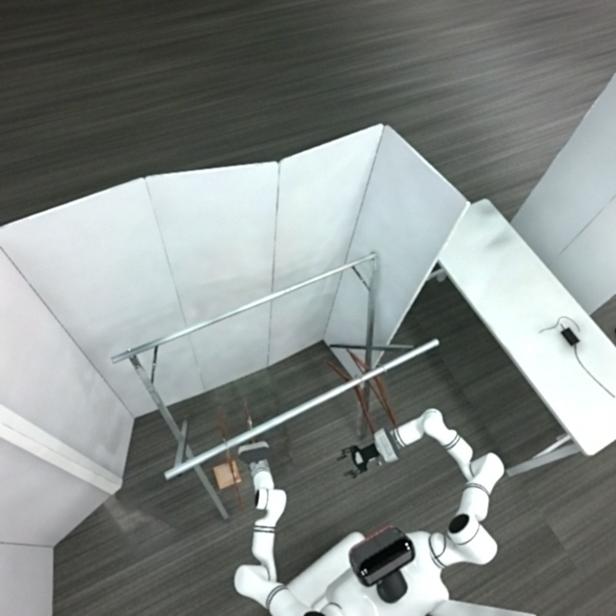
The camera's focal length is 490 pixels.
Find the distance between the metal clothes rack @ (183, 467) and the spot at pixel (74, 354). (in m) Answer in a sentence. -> Between the metal clothes rack @ (183, 467) and the spot at pixel (74, 354), the distance is 0.70 m.
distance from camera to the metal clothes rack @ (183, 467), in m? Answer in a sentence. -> The depth of the metal clothes rack @ (183, 467) is 1.64 m.
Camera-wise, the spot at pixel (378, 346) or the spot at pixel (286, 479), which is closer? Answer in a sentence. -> Looking at the spot at pixel (378, 346) and the spot at pixel (286, 479), what sits nearer the lens is the spot at pixel (378, 346).
